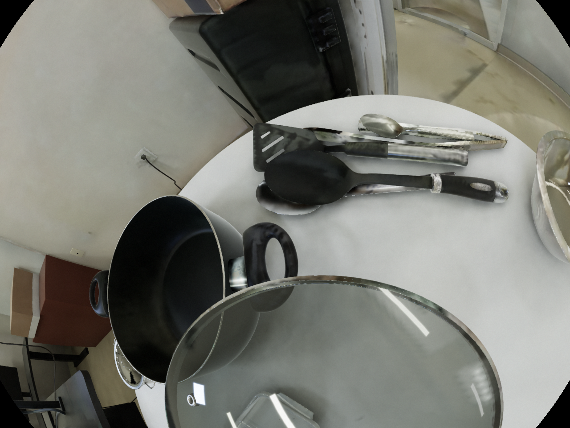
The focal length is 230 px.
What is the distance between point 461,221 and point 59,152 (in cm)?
146.7

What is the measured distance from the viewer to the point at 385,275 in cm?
24.5

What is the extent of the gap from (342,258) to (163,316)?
31.8 cm

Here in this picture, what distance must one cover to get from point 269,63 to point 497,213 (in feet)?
1.793

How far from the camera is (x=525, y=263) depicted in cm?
17.1

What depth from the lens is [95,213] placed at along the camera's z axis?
1.072 meters

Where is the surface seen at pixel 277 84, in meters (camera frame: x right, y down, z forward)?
(-0.019, -0.336, 0.523)

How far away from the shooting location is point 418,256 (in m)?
0.237

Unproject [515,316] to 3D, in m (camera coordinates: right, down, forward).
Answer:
(0.287, 0.128, 0.157)

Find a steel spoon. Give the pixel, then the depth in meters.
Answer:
(372, 120), 0.285 meters

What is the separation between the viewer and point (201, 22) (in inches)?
12.96

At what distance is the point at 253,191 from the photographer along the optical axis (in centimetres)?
35.6

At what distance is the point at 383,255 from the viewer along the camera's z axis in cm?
25.4

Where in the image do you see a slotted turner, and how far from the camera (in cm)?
(388, 149), 27.1 cm

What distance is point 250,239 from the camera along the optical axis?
202 millimetres

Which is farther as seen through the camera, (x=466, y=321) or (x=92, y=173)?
(x=92, y=173)

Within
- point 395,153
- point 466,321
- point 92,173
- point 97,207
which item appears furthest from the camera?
point 97,207

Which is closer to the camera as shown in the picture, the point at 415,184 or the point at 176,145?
the point at 415,184

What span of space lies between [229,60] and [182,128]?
32.63 inches
